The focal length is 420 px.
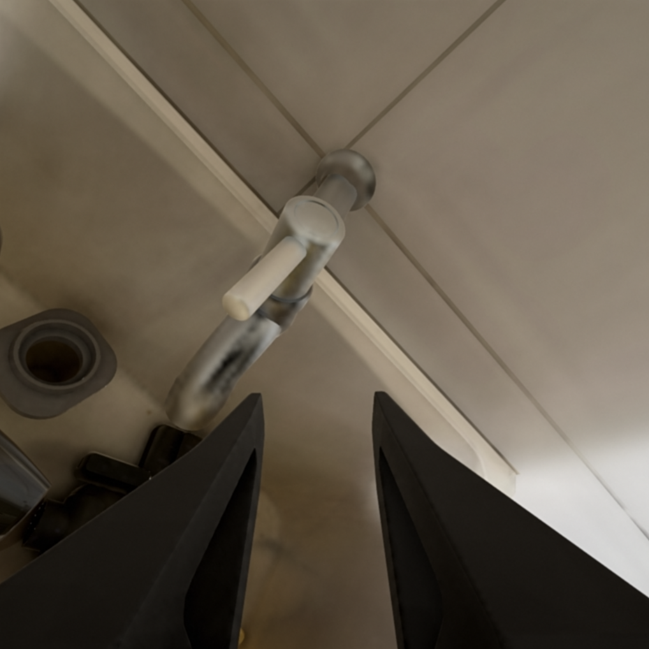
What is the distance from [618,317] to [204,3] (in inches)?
11.97

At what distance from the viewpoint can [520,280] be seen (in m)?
0.267

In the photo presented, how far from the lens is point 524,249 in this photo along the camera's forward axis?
255 mm

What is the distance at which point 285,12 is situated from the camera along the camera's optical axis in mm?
224

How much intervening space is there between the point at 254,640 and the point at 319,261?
439 millimetres

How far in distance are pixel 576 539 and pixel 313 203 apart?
0.432 m

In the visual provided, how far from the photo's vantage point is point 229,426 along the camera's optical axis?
9.1cm

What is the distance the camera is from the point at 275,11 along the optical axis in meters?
0.226

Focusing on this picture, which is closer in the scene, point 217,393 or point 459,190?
point 217,393

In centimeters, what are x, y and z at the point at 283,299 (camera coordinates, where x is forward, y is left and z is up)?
(15.6, 1.5, 0.9)

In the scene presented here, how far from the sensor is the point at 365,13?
212mm

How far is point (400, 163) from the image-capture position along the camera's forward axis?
250 millimetres

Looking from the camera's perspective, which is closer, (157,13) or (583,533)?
(157,13)

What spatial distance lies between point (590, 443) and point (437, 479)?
0.324 metres

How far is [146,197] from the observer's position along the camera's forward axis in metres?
0.311

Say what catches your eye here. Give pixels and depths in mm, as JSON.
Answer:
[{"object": "grey vacuum filter", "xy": [62, 351], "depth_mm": 386}, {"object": "wall tap", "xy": [213, 384], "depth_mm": 161}]

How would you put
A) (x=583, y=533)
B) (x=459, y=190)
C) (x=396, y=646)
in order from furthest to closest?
(x=583, y=533)
(x=396, y=646)
(x=459, y=190)

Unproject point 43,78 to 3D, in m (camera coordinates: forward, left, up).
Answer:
(0.282, 0.189, 0.165)
